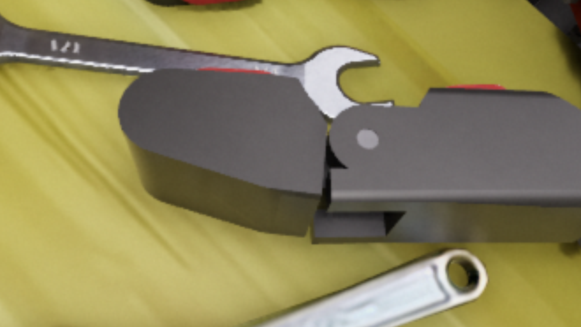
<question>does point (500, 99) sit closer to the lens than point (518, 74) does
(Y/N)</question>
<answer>Y</answer>
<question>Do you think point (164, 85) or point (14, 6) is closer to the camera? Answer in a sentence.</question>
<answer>Comparing point (164, 85) with point (14, 6), the nearer to the camera is point (164, 85).</answer>
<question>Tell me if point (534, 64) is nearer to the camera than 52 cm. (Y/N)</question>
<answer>Y</answer>
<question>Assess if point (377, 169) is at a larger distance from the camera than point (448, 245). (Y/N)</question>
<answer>N</answer>
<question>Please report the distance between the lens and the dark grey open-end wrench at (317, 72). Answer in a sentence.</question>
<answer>Along the camera's viewing axis, the dark grey open-end wrench at (317, 72) is 20.9 cm out.</answer>
